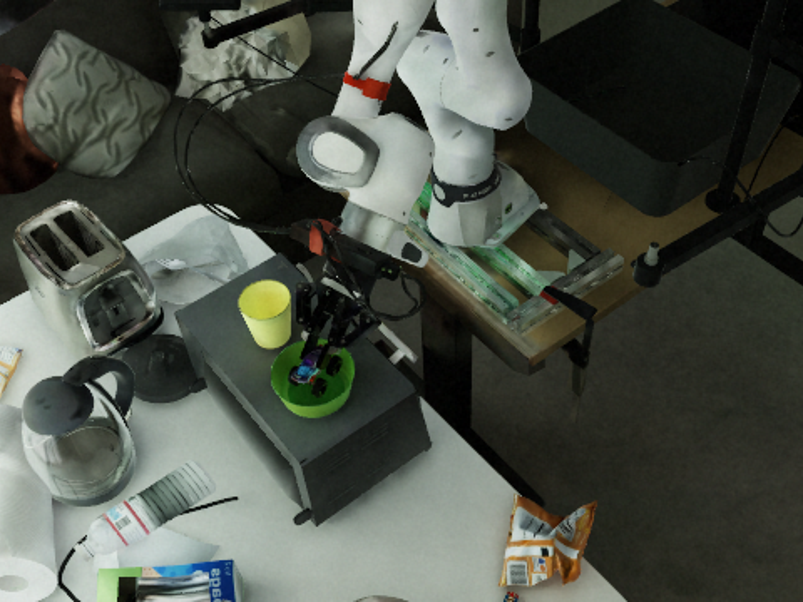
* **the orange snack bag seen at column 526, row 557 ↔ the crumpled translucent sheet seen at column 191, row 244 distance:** 0.9 meters
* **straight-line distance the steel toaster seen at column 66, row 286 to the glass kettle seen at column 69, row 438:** 0.3 meters
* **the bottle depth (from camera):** 1.4 meters
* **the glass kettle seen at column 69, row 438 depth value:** 1.4 meters
